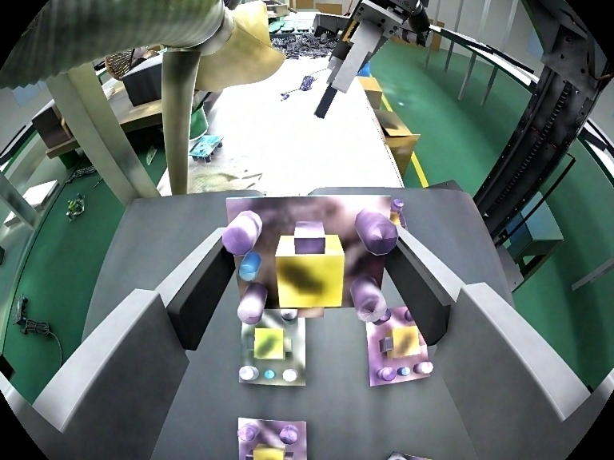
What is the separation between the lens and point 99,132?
0.15 m

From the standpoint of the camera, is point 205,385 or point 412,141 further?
point 412,141

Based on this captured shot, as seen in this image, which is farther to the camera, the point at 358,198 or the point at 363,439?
the point at 363,439

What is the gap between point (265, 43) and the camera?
0.24m

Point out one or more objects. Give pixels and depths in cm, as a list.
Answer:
- circuit board [270,253]: 7.8 cm

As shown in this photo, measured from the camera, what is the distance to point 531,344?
21 millimetres

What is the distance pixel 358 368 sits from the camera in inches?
5.24

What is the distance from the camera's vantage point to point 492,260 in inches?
6.76

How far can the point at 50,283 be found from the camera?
0.725ft

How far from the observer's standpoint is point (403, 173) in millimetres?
1307

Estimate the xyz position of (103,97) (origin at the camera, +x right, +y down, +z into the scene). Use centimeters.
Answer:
(-19.2, -12.6, 14.1)

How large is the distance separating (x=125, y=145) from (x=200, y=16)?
150 mm

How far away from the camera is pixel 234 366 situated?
0.439 feet

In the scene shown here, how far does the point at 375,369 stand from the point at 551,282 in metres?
1.74

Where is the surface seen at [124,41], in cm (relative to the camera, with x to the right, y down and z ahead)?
(-12.0, -12.4, 8.7)

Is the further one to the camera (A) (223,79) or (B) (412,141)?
(B) (412,141)

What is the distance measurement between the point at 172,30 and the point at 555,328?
6.072 feet

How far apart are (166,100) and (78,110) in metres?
0.10
